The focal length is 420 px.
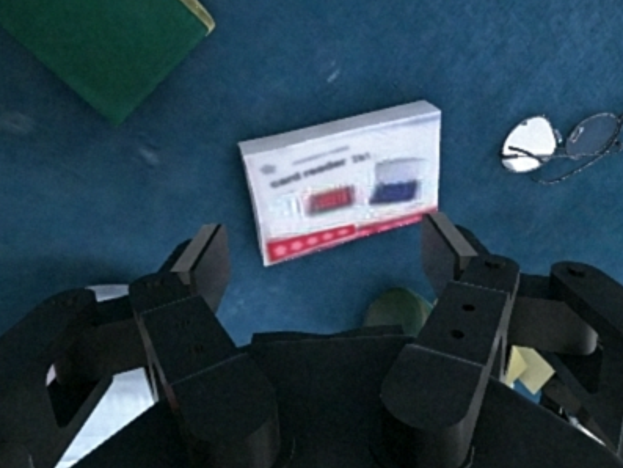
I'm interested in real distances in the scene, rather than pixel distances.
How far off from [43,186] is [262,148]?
0.126 meters

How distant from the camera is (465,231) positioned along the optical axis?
13.9cm

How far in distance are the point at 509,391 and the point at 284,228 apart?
222 millimetres

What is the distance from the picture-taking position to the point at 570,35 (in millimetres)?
288

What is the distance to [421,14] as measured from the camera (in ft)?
0.825

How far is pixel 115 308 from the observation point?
11.1cm

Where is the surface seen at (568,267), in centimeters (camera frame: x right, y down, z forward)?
(6.2, 0.8, 10.1)

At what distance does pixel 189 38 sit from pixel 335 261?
0.659 ft

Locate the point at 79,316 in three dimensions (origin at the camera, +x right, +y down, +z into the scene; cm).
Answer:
(-5.1, 1.7, 10.1)

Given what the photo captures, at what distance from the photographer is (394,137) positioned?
269 mm

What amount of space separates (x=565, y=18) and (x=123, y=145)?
31.3 centimetres

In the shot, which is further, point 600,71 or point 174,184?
point 600,71

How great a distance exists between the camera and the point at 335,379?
77mm

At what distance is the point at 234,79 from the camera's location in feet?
0.801

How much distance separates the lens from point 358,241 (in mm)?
339

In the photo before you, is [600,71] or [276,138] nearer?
[276,138]

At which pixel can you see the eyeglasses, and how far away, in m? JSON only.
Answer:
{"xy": [582, 137], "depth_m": 0.340}

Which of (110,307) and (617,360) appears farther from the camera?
(110,307)
